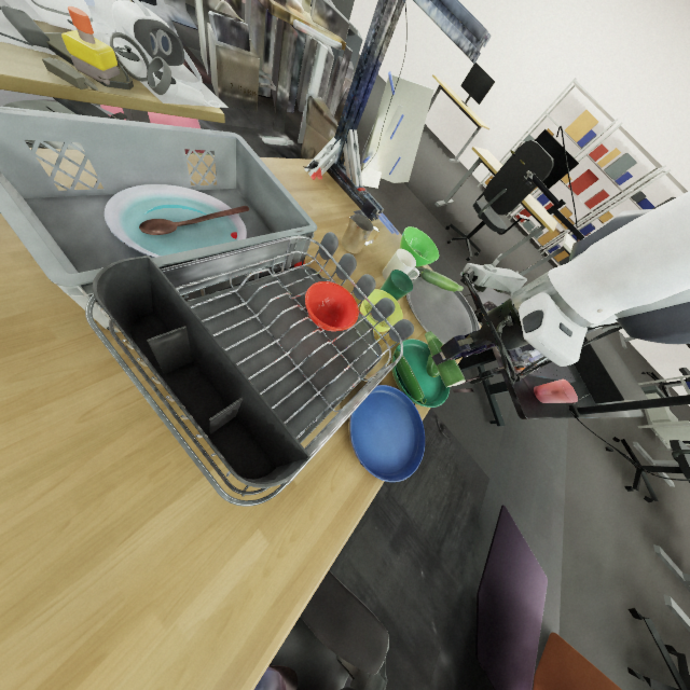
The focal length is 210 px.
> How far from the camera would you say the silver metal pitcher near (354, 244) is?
The silver metal pitcher near (354, 244) appears at a camera distance of 0.622 metres.
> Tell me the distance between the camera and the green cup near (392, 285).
The image puts the green cup near (392, 285) at a depth of 0.545 metres.
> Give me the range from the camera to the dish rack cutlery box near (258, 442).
The depth of the dish rack cutlery box near (258, 442) is 0.292 metres.
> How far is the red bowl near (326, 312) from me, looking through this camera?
Measured from the camera, the red bowl near (326, 312) is 0.447 metres away.
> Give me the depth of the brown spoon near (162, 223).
From the viewpoint of this photo, the brown spoon near (162, 223) is 0.407 metres away.
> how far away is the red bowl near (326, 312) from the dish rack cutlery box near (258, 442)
The straight-line distance between the dish rack cutlery box near (258, 442) and the red bowl near (326, 312) is 0.273 metres.
